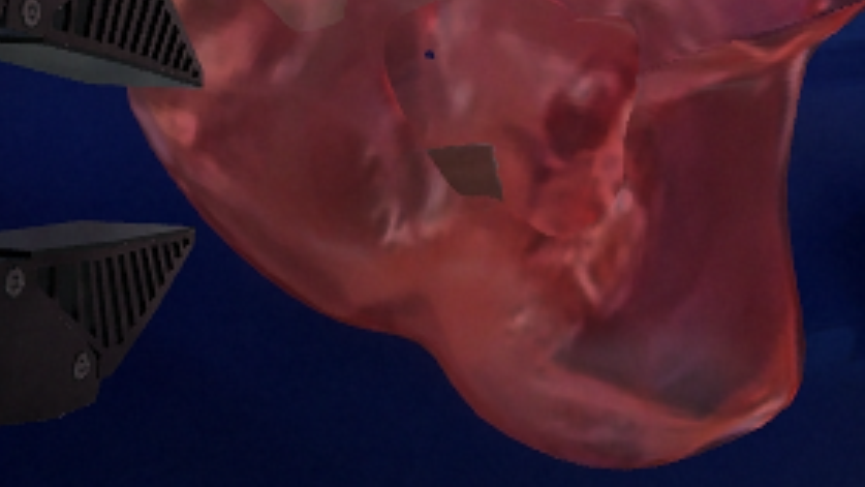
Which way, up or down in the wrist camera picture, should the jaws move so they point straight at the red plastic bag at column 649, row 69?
up
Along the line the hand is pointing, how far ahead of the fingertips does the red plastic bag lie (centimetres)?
about 7.0 centimeters
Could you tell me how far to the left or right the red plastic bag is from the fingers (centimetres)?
12.8 centimeters right
